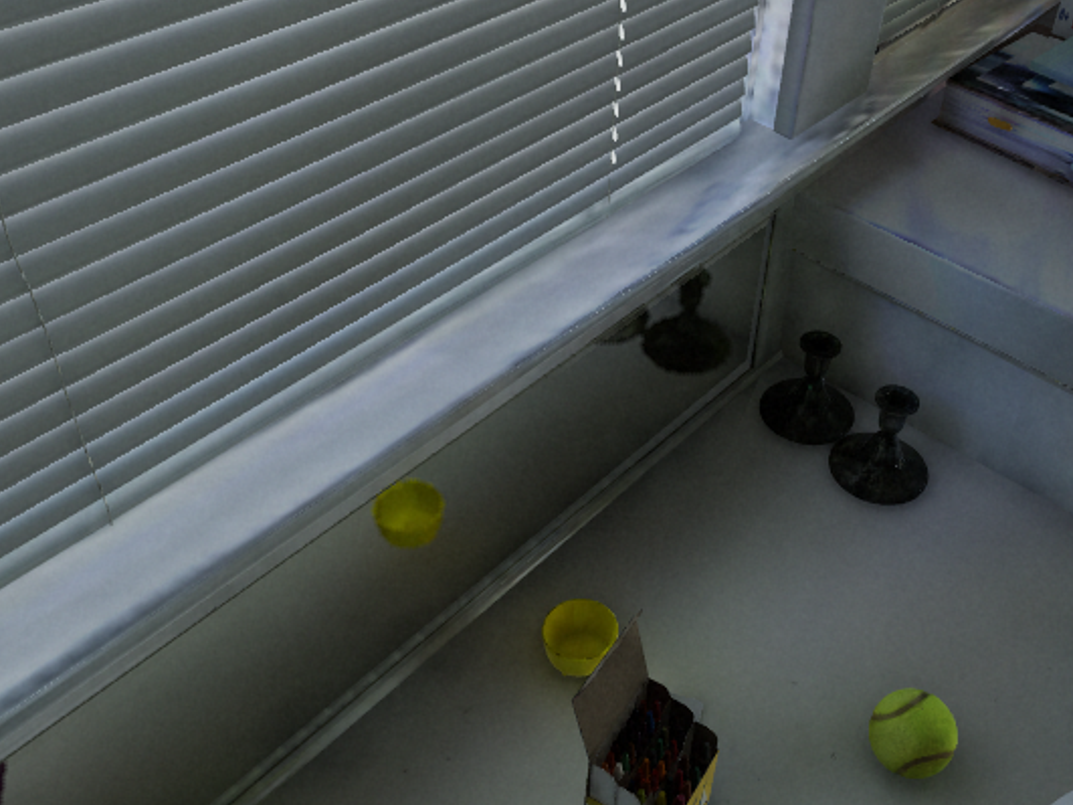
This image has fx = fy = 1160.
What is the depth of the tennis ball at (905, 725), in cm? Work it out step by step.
True size ≈ 6.2 cm
Endpoints: (881, 701), (945, 766)
Apparent size = √((945 - 881)² + (766 - 701)²) = 91 px
Distance from the camera = focal length · true size / apparent size = 1160 · 6.2 / 91 = 79.0 cm
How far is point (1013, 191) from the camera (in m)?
1.086
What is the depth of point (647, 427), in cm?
104.5
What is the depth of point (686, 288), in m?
0.981
